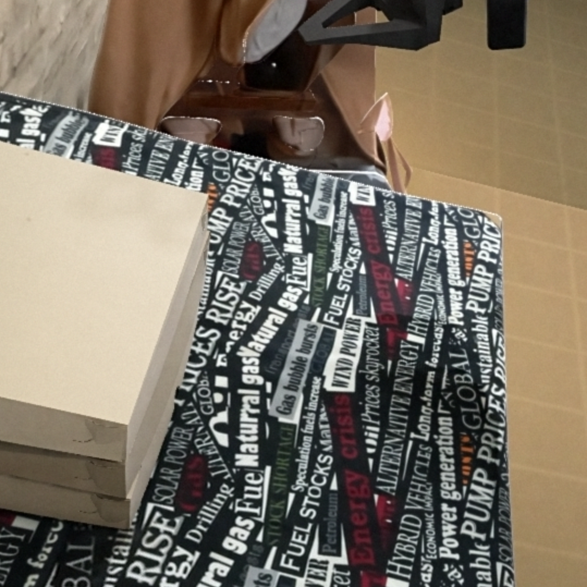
Tell me how far into the scene the surface at (146,413) sits, measured from the camera. In centimeters, please.
Answer:
90.4
whats closer to the camera the surface at (153,373) or the surface at (266,87)
Answer:
surface at (153,373)
Distance between the surface at (98,363) and the surface at (75,471) please
In centimeters, please.
Answer:
9.3
Give the depth of the surface at (81,378) relative to the camera. In centimeters, please.
Answer:
85.0
Which is closer to where the photo was taken from, the surface at (75,471) or the surface at (293,37)?
Answer:
surface at (75,471)
